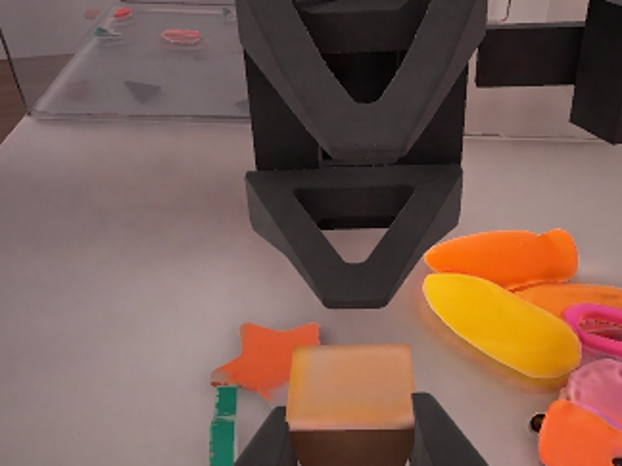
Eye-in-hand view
Seen from the camera, the point at [304, 376] lies at a depth of 11.0 cm.
The depth of the point at [365, 27] is 18.2 cm.
Comparing the small tan block at [363, 384] with the point at [217, 397], the object at greater depth is the point at [217, 397].
The segment joining the small tan block at [363, 384] and the point at [310, 438] has a length of 1.3 cm.
In camera coordinates, the point at [392, 455] has a depth of 10.4 cm.
The range from the camera to the point at [256, 328] is 32.4 cm.
From the point at [365, 27] to the point at [217, 397] it is 14.2 cm.
The point at [310, 438] appears at a camera distance of 10.1 cm.
